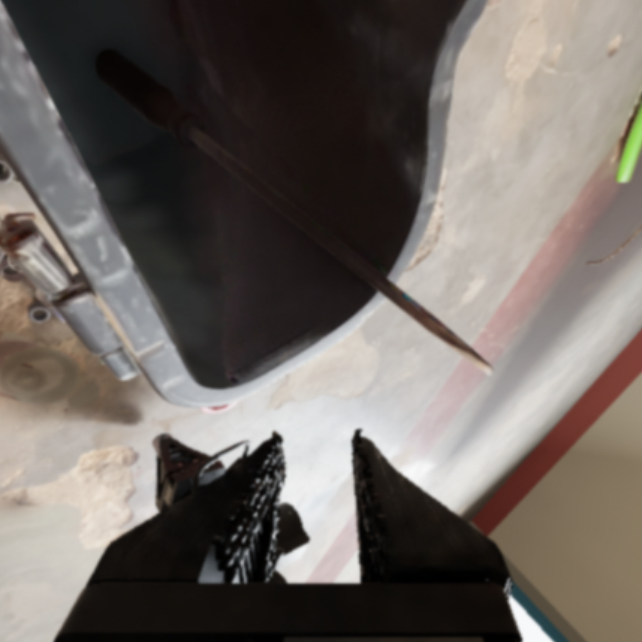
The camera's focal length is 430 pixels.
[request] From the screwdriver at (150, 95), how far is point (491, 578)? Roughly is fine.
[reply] 36 centimetres
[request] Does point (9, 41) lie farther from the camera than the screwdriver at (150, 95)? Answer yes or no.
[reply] no
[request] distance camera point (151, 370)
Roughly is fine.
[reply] 19 centimetres
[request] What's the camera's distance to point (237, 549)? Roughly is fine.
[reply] 8 centimetres
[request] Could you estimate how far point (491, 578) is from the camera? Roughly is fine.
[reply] 7 centimetres
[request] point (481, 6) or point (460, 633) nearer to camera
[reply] point (460, 633)
